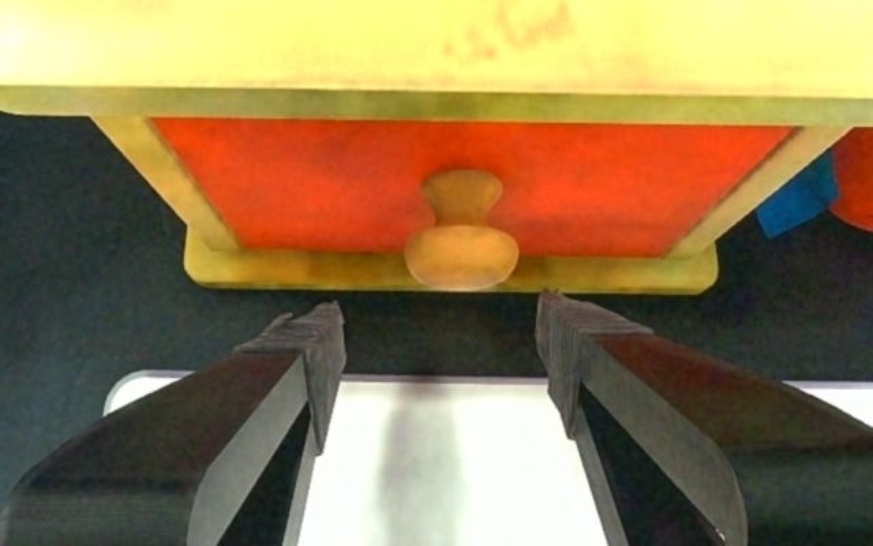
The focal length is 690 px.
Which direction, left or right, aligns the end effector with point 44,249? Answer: Left.
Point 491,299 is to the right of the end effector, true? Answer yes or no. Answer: Yes.
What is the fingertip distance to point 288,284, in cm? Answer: 6.1cm.
